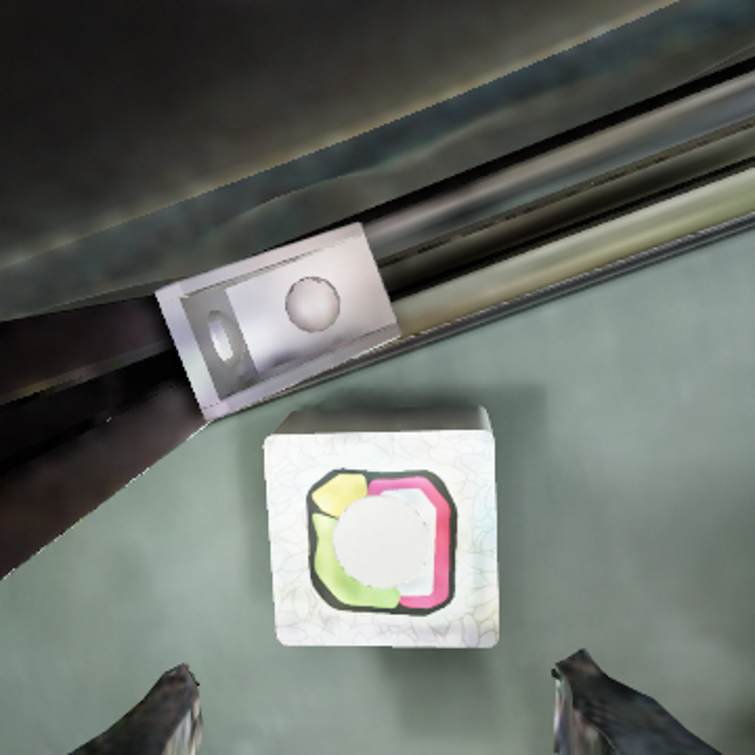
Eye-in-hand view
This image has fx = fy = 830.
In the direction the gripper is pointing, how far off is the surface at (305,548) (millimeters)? 21 mm
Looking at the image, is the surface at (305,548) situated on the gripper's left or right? left
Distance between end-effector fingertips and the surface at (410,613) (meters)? 0.017 m
